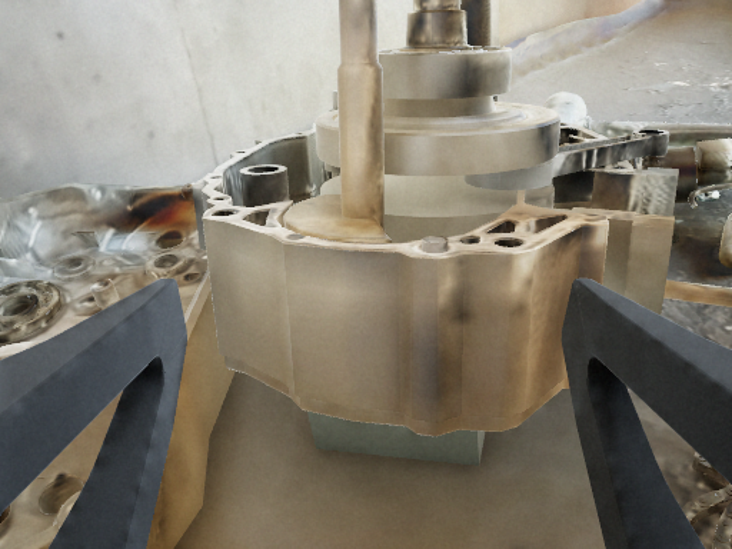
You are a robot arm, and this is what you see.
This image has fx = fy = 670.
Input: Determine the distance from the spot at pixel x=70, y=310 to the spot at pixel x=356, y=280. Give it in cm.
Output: approximately 23.7 cm
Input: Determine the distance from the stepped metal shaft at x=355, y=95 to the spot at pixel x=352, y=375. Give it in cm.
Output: approximately 9.5 cm
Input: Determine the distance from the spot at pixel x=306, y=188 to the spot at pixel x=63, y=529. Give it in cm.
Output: approximately 35.3 cm
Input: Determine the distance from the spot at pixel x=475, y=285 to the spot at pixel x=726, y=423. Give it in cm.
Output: approximately 13.7 cm
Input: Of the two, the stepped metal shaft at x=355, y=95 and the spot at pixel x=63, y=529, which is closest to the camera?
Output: the spot at pixel x=63, y=529
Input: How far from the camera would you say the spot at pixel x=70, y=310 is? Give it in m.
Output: approximately 0.381 m
